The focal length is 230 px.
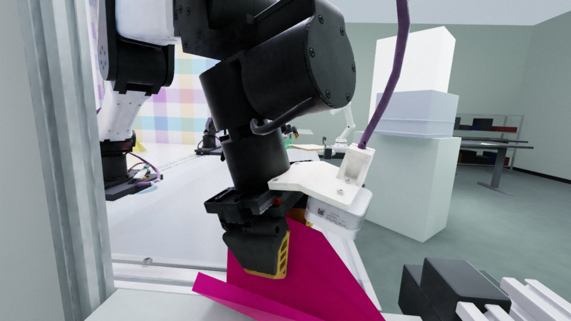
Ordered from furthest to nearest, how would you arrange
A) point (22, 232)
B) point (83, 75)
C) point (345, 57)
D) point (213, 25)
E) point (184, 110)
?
point (184, 110) → point (22, 232) → point (83, 75) → point (213, 25) → point (345, 57)

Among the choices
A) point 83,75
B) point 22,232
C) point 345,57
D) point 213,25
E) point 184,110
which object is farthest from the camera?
point 184,110

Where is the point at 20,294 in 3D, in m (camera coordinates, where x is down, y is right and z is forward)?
(0.151, -0.298, 0.264)

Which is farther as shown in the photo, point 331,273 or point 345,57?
point 331,273

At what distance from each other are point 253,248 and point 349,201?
0.307 feet

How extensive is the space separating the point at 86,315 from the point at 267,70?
287 millimetres

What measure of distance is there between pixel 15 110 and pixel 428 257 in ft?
1.393

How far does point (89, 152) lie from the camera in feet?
0.715

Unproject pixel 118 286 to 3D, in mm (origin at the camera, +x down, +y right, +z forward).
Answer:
(139, -184, 260)

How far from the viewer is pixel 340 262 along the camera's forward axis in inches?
8.57

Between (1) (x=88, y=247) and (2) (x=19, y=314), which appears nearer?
(1) (x=88, y=247)

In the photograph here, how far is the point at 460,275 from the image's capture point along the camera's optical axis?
204 millimetres

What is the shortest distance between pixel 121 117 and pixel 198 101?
1.079m

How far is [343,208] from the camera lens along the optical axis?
0.161m

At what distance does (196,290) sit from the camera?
21.1 centimetres

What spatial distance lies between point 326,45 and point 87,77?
21.3cm

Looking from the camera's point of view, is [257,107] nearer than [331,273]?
Yes

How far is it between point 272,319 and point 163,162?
0.853 meters

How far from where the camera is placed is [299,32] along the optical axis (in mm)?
129

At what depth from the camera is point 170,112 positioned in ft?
4.877

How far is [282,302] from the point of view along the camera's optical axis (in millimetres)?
238

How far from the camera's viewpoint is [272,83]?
0.476 feet

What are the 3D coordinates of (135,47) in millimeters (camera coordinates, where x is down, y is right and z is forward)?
(-168, -223, 349)
